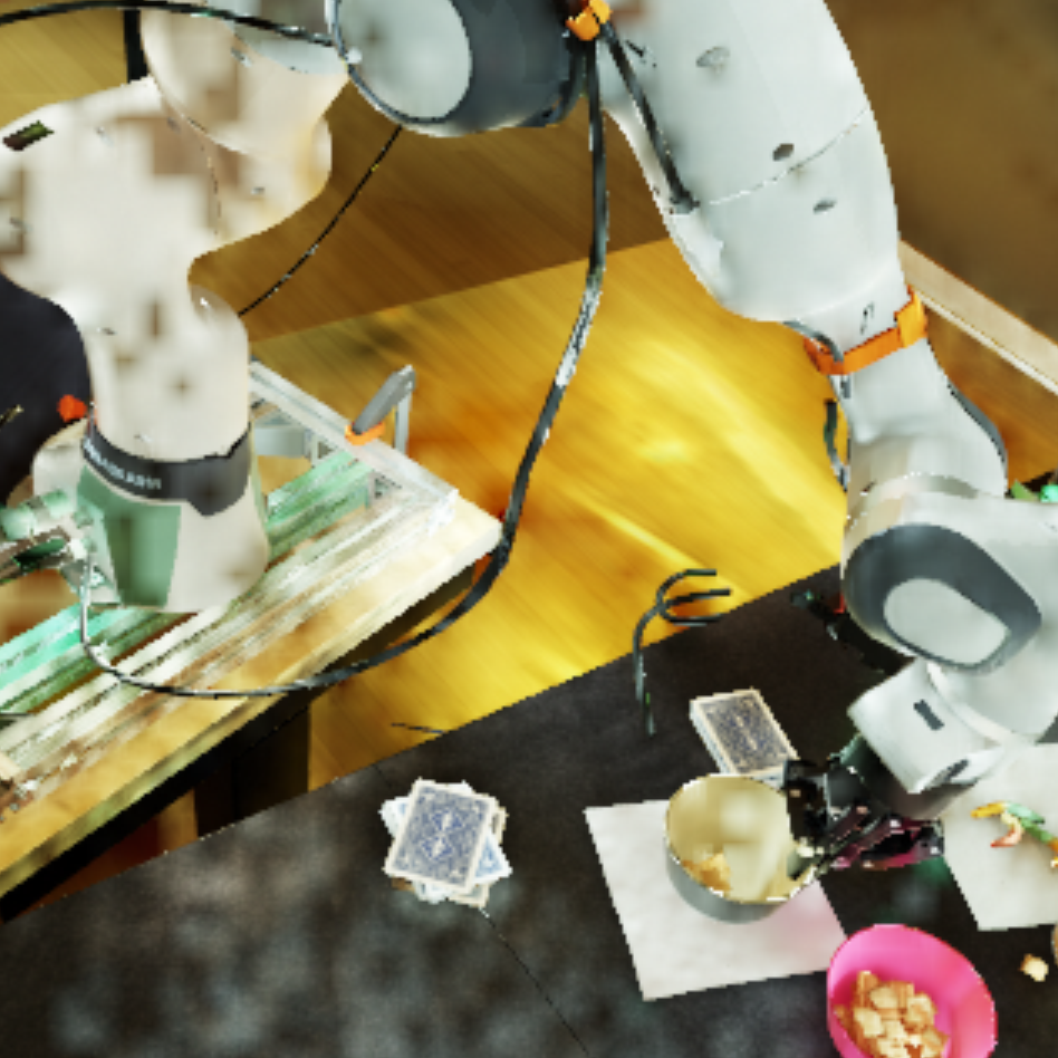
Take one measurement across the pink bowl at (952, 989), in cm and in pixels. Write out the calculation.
Actual size ~ 11.4 cm
Edge pixels: (826, 1009), (993, 1009)
Size in pixels = 993 - 826 = 167 px
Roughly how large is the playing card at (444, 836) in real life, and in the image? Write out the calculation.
Actual size ~ 6.2 cm
Edge pixels: (401, 823), (481, 848)
Size in pixels = sqrt((481 - 401)**2 + (848 - 823)**2) = 84 px
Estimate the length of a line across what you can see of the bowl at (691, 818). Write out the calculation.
Actual size ~ 11.4 cm
Edge pixels: (697, 777), (763, 916)
Size in pixels = sqrt((763 - 697)**2 + (916 - 777)**2) = 154 px
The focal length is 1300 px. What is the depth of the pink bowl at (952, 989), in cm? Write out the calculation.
Depth = focal length * actual size / size in pixels = 1300 * 11.4 / 167 = 88.7 cm
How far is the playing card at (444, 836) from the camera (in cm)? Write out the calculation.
Depth = focal length * actual size / size in pixels = 1300 * 6.2 / 84 = 96.0 cm
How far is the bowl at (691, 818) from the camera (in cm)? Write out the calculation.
Depth = focal length * actual size / size in pixels = 1300 * 11.4 / 154 = 96.2 cm
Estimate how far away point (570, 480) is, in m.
2.517
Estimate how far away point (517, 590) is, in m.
2.269
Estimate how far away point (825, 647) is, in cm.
119.6
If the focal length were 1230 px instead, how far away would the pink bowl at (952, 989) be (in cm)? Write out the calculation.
Depth = focal length * actual size / size in pixels = 1230 * 11.4 / 167 = 84.0 cm
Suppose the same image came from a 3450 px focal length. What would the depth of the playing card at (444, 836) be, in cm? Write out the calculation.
Depth = focal length * actual size / size in pixels = 3450 * 6.2 / 84 = 254.6 cm
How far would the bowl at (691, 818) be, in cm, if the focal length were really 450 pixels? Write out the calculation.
Depth = focal length * actual size / size in pixels = 450 * 11.4 / 154 = 33.3 cm
